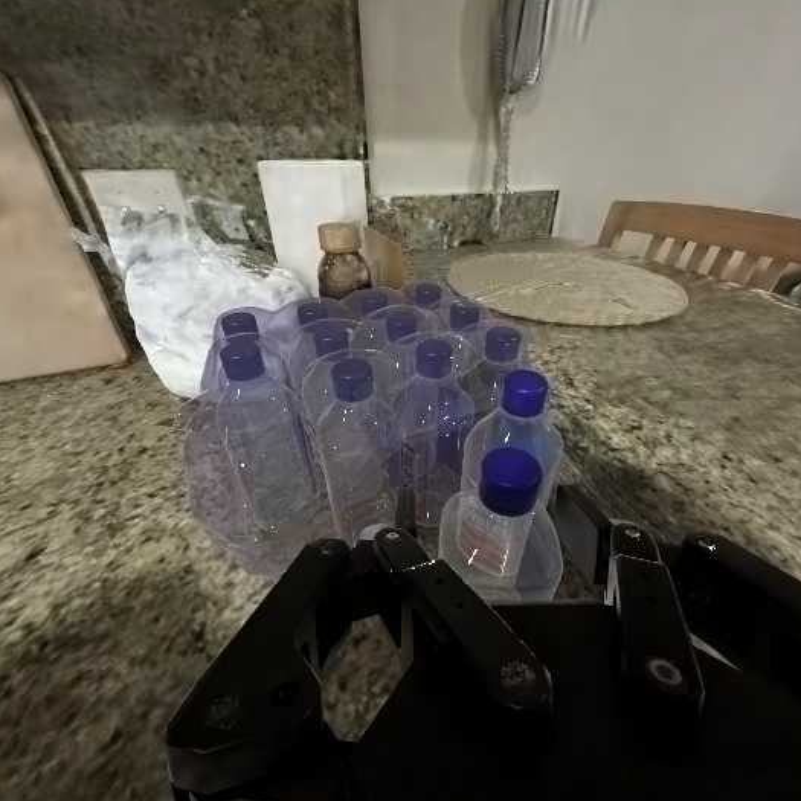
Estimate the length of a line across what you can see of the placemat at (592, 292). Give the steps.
Physical span: about 35.5 cm
Edge pixels: (447, 277), (688, 302)
Span in pixels = sqrt((688 - 447)^2 + (302 - 277)^2) = 242 px
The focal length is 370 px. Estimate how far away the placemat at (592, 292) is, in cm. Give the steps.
Distance = focal length * physical span / span in pixels = 370 * 35.5 / 242 = 54.3 cm
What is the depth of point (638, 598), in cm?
8.1
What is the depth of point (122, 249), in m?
0.424
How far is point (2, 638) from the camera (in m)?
0.275
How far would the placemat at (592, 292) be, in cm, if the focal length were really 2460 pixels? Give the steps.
Distance = focal length * physical span / span in pixels = 2460 * 35.5 / 242 = 360.9 cm
